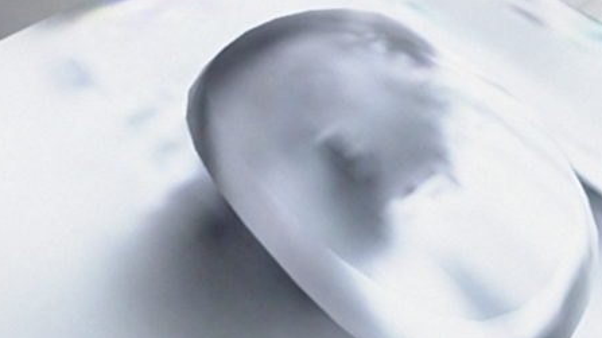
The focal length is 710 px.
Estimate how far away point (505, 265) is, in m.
0.15
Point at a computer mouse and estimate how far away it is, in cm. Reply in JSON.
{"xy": [442, 243], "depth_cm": 14.7}
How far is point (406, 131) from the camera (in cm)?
16.3
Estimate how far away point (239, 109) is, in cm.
17.5
